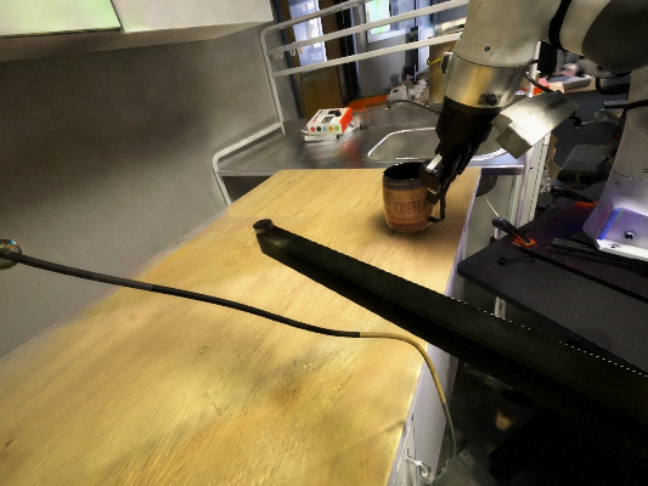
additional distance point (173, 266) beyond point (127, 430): 30.7cm
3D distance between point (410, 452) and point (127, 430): 40.4cm
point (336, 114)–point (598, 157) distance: 150.0cm
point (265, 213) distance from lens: 81.0cm
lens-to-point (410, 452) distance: 47.8cm
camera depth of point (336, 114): 136.9cm
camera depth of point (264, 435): 32.4cm
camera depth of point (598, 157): 172.6cm
